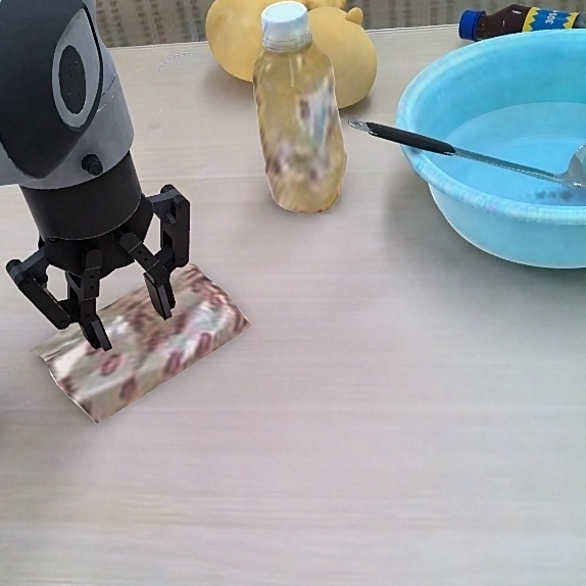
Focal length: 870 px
* **dist the spot at pixel <322, 460> to the bottle at <295, 81>:** 30.6 cm
* **dist the spot at pixel <182, 572> to the ladle at <393, 133>:** 35.3 cm
* **dist the spot at pixel <161, 46> to the spot at pixel <39, 381>:** 52.5 cm
* **dist the spot at pixel <530, 446> to the spot at pixel <411, 430>:** 7.9 cm
* **camera depth of the bottle at <295, 81>:** 70.3 cm
* **farther from camera (the spot at pixel <182, 572> vs the ladle at <393, 133>):** the ladle at <393, 133>
* **the spot at pixel <530, 446> range from camera:** 57.7 cm
